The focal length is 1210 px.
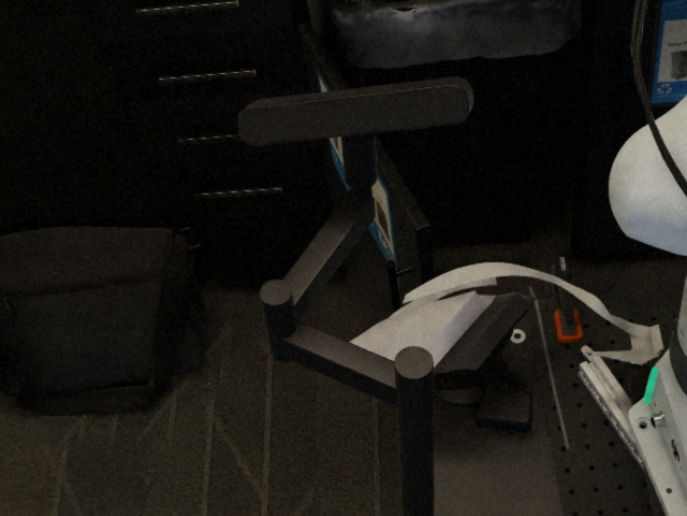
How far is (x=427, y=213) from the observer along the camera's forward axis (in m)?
2.33

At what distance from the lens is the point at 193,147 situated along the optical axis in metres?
2.08

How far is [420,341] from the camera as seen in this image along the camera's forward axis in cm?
123.1

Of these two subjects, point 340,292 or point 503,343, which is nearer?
point 503,343

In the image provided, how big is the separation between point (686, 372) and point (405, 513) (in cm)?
31.3

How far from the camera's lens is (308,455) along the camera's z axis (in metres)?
2.17

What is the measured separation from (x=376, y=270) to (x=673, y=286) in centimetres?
68.4

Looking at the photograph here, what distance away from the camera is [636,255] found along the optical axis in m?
2.35

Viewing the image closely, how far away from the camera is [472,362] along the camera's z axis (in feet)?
4.00

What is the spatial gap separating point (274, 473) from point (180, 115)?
65.3cm

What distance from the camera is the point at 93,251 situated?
218.8cm

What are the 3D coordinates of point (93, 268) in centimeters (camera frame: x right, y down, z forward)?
(-45.1, 1.8, 218.6)

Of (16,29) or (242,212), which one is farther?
(242,212)

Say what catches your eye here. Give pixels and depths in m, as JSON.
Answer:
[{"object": "drawer", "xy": [147, 82], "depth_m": 1.962}, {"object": "bag", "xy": [141, 306], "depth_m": 2.212}]

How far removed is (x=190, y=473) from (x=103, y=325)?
12.38 inches

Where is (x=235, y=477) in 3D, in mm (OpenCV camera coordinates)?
(-193, 393, 2159)

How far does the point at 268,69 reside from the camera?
6.360 ft
